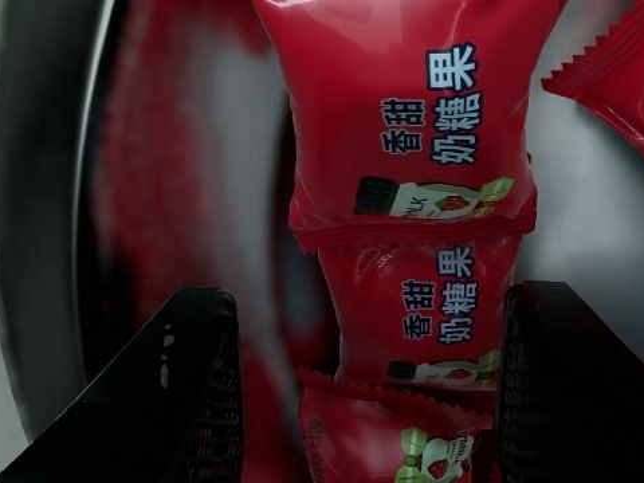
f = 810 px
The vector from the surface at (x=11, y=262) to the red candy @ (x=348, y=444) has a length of 5.8cm.
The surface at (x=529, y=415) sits 7.8cm from the camera.
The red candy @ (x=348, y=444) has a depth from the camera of 11.7cm.
